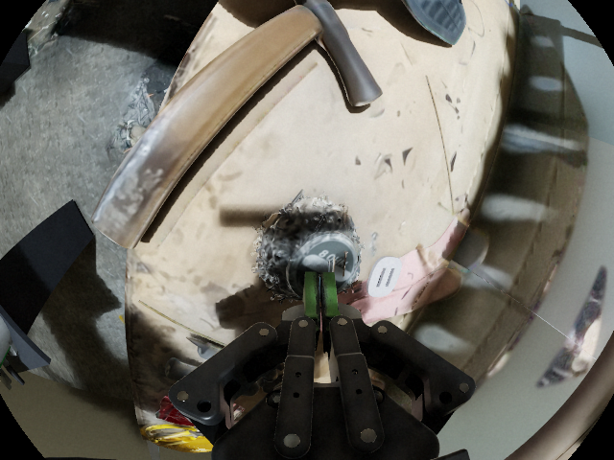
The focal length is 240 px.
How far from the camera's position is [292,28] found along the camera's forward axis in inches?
3.91

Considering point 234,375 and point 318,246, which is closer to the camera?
point 234,375

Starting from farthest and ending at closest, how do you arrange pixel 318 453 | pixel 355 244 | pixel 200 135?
pixel 355 244 > pixel 200 135 > pixel 318 453

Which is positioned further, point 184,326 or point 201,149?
point 184,326

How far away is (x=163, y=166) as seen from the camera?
10.4 cm

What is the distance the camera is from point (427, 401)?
0.231 ft

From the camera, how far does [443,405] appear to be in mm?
63

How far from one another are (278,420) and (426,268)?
0.273 meters

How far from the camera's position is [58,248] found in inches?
14.03

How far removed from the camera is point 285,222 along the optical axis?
0.155 m

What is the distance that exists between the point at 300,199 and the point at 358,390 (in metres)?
0.127

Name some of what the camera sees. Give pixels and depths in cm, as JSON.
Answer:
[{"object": "white buckle", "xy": [370, 285], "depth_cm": 23.3}, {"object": "pink flat elongated cutout", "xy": [441, 283], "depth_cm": 30.4}, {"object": "pale pink flat cutout", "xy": [427, 258], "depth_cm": 27.2}]

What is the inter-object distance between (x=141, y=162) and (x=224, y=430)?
0.127 m

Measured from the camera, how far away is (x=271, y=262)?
156 millimetres

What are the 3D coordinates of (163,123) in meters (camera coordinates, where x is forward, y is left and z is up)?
(0.096, 0.071, 0.053)

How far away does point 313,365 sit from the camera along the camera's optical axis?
0.084m

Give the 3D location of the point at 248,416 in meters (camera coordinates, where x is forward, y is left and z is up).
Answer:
(0.068, 0.021, -0.069)

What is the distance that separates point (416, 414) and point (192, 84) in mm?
186
